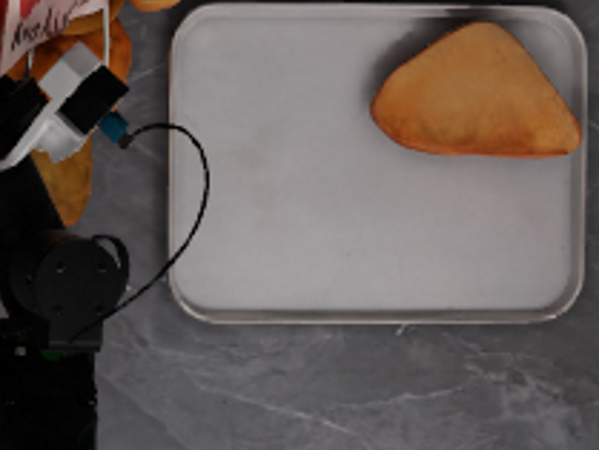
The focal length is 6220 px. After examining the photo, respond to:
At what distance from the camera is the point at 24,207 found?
3921 mm

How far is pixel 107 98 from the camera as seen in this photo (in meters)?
3.87

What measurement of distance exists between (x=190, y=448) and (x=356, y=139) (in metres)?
0.24

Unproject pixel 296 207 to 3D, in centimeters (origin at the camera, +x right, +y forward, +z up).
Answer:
(-0.2, 429.4, 1.2)

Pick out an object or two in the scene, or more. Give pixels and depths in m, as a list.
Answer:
- orange brown fake bread (468, 98): 4.301 m

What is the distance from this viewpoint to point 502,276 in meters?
4.34

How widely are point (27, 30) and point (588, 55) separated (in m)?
0.59

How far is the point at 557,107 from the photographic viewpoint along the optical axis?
4.32 meters

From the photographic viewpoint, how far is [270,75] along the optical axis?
4286 millimetres

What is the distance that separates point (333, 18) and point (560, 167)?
0.20 meters

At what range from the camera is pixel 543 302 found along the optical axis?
14.286 ft

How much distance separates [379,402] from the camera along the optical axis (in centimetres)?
432.2

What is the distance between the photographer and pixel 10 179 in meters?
3.92

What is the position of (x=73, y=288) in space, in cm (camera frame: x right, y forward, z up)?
(-14.1, 386.5, -3.9)
